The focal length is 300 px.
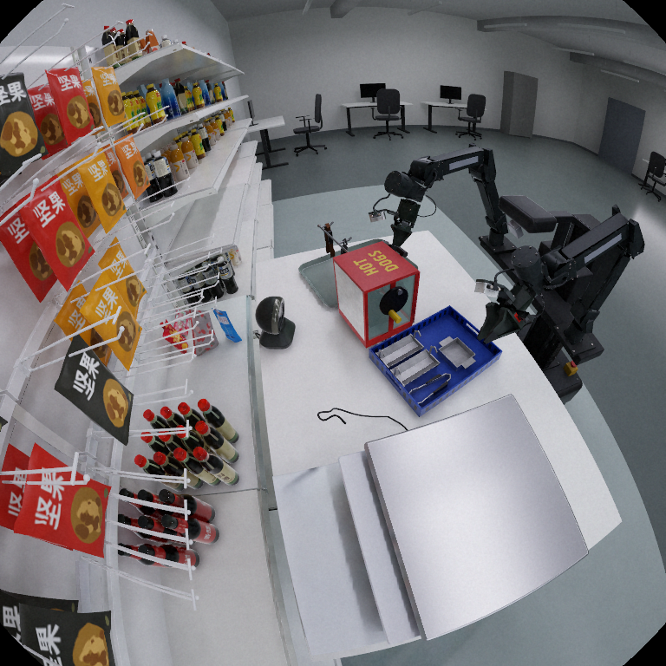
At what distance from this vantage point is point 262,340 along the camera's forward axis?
0.803m

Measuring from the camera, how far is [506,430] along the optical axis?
0.382 metres

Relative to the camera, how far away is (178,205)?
1071 millimetres

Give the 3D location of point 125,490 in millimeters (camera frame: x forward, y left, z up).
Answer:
(568, 522, -396)

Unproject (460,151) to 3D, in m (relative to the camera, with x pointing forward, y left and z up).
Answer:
(0.727, -0.372, 0.532)

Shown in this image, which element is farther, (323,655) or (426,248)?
(426,248)

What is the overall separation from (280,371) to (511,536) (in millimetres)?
624

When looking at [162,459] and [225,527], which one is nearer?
[162,459]

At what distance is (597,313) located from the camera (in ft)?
2.026

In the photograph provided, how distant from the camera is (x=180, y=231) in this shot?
1.453 m

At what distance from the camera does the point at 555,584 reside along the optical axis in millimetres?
733

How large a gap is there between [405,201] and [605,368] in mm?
1802

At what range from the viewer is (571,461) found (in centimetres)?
49.7

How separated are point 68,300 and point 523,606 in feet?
6.063

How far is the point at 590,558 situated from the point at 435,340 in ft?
4.469

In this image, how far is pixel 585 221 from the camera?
0.763m

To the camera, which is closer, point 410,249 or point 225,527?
point 225,527
